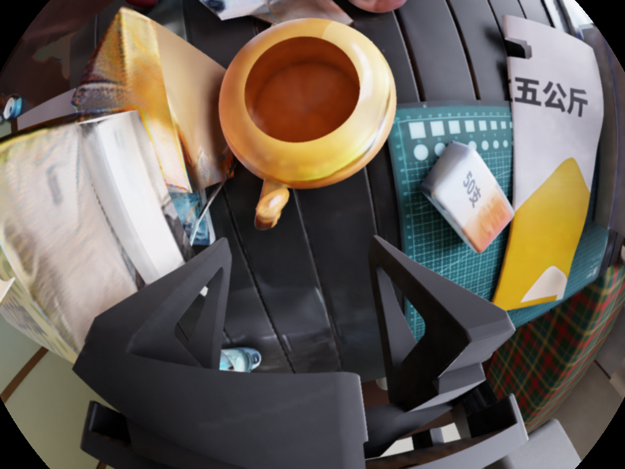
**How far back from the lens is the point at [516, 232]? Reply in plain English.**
The point at [516, 232] sits about 18.6 centimeters away.

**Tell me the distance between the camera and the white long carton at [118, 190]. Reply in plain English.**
The depth is 7.4 centimeters.

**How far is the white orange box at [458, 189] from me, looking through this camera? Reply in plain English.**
Close to 15.3 centimeters.

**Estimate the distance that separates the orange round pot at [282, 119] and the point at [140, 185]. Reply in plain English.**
Roughly 11.4 centimeters in a straight line.

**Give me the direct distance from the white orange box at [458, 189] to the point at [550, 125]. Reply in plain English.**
Looks like 14.9 centimeters.

